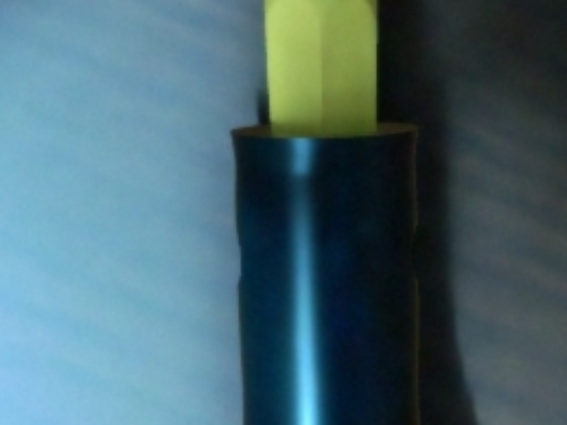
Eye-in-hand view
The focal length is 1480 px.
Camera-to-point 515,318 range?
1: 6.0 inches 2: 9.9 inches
1
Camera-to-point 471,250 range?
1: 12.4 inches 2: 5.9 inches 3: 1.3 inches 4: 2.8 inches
2
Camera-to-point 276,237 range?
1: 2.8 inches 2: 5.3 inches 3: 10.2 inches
2
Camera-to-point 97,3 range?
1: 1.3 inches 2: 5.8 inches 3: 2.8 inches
2
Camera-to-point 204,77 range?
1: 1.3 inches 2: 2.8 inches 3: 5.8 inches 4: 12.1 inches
3
